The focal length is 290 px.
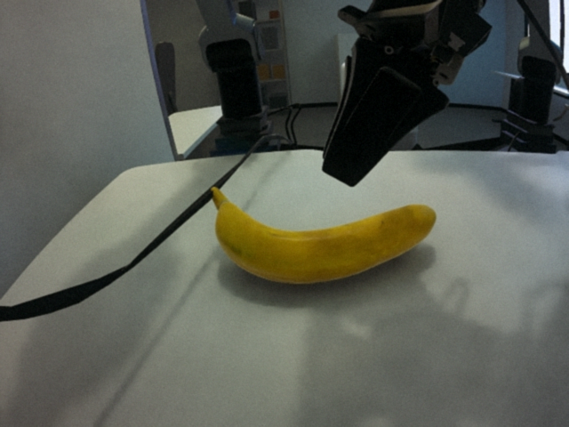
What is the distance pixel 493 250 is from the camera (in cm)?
21.8

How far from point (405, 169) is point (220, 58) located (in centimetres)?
33.5

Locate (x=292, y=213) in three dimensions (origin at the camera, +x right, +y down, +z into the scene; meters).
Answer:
(0.008, 0.000, 0.306)

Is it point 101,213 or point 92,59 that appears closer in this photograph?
point 101,213

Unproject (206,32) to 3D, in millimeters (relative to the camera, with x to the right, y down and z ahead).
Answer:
(-119, -277, 379)

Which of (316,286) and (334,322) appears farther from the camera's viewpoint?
(316,286)

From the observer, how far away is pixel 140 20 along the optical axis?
0.58 metres

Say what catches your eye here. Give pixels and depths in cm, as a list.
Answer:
- yellow banana (235, 236): 21.0 cm

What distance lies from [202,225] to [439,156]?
1.181 ft

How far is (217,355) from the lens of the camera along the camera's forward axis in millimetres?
169

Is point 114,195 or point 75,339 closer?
point 75,339

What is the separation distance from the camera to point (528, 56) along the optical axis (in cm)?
37.2

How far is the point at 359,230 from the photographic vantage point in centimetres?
20.3

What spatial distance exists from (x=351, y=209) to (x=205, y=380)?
0.709 ft

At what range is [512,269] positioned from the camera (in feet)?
0.64

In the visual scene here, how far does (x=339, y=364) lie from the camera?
15.7 centimetres

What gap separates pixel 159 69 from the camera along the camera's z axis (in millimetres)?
1596

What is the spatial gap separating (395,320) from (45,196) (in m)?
0.48
